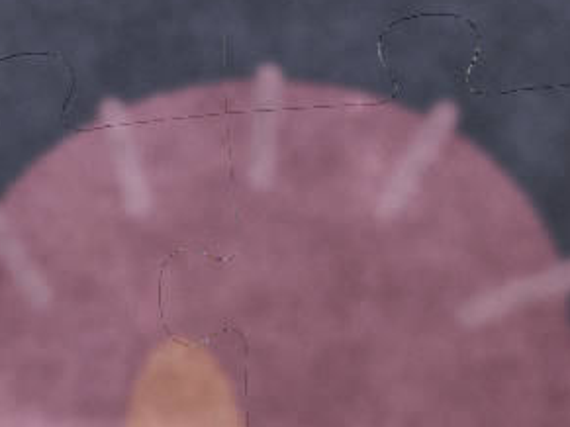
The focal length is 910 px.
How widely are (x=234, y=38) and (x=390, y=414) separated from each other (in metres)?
0.051

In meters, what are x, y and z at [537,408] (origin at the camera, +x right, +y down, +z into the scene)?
(0.031, 0.024, 0.110)

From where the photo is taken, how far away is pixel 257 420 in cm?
11.3

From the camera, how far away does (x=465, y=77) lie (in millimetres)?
114

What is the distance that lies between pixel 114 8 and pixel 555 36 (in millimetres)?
56

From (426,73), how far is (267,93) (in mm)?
20

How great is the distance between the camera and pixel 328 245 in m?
0.114

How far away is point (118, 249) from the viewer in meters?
0.116

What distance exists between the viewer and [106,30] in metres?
0.119

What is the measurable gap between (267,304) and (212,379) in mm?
12

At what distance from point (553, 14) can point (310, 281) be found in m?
0.044

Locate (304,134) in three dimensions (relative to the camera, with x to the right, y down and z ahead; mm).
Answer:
(2, -10, 115)

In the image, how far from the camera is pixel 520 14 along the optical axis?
11.4cm

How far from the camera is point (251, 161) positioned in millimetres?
115

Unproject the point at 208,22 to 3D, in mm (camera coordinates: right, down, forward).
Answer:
(-10, -24, 117)

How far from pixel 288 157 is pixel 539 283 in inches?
1.35

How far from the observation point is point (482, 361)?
4.36 inches

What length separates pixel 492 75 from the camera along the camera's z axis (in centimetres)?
11.3
